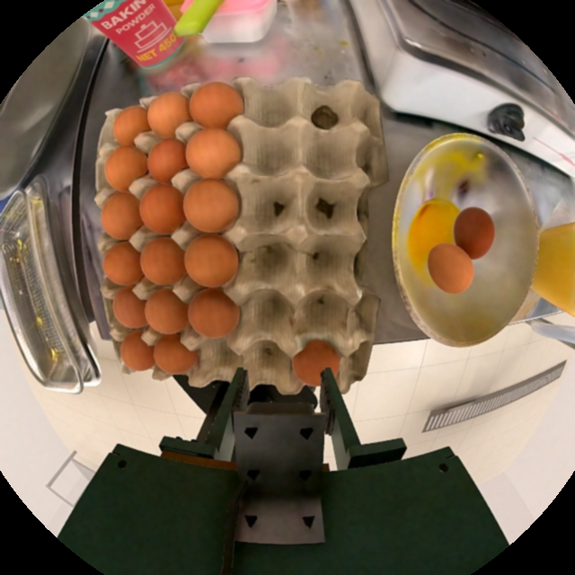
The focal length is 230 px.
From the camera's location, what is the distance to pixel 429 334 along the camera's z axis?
0.163 m

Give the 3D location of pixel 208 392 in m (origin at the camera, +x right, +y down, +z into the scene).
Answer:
(-0.311, 0.414, 0.831)

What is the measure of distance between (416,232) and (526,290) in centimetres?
14.1

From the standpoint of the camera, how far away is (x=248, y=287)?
197 mm

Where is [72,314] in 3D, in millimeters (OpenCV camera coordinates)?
(-272, 35, 207)

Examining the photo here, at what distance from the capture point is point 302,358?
0.200 meters

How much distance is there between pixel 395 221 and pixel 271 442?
0.147 m

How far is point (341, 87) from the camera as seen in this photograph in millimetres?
154

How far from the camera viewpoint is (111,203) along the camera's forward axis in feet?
0.530

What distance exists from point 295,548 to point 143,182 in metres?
0.253

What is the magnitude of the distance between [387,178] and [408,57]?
114 millimetres

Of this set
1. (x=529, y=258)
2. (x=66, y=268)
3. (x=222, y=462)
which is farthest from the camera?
(x=66, y=268)

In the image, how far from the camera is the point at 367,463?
0.262 feet

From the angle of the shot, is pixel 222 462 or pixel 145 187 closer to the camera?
pixel 222 462

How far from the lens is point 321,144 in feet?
0.623

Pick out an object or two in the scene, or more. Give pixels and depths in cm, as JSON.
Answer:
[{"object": "light brown egg", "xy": [448, 275], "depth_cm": 17.9}, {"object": "rectangular container", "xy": [29, 252], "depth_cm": 21.5}, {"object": "dark brown egg", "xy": [482, 232], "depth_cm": 16.3}]

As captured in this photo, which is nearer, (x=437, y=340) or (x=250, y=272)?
(x=437, y=340)

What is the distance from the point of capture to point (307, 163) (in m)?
0.193
